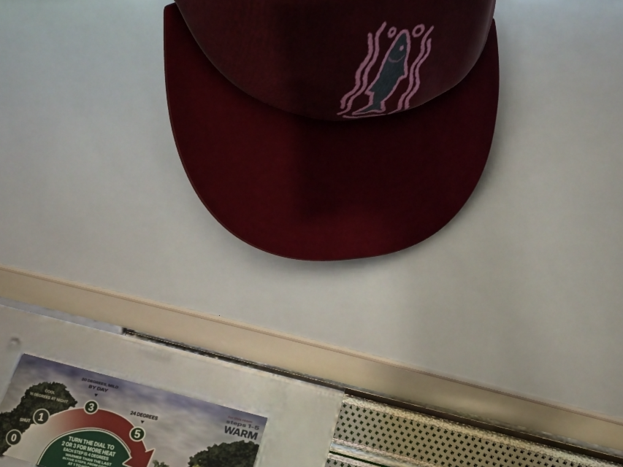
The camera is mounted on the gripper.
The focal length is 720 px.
Which of these is closer to the viewer: point column 451, row 74 or point column 366, row 44?
Answer: point column 366, row 44
What is the depth separation between point column 198, row 22 and point column 313, row 252, the farther of the two? I need it in millimetres. Digits only.
Answer: 59
does point column 228, row 176 sit further than 170 mm away from the lens
Answer: Yes.
distance from camera to point column 237, row 173? I need it in millimetres. Digits only.
Answer: 355
In this picture, how far from the camera is point column 312, row 41? I need it in millimetres. Digits only.
Answer: 302
how far apart point column 198, row 22 and point column 228, row 176
I need it in millimetres. Digits only.
Answer: 75
